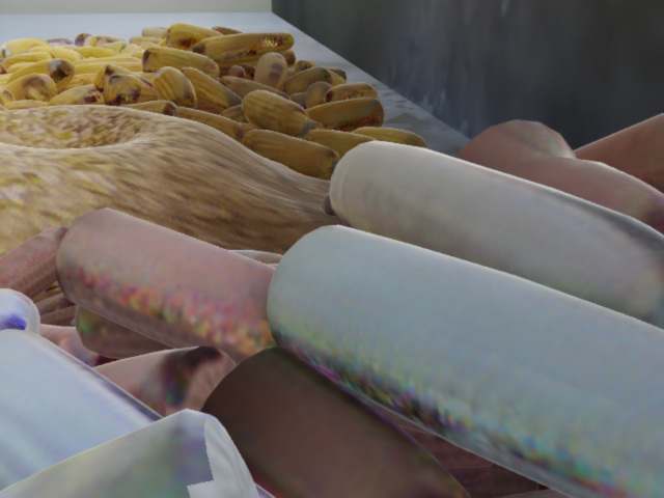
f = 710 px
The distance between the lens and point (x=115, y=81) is 42.0 inches.
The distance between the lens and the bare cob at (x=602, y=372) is 5.2 inches.
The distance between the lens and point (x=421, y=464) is 6.4 inches.
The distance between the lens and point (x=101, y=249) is 9.1 inches.
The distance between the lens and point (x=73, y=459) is 5.0 inches.
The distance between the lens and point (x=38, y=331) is 13.1 inches.
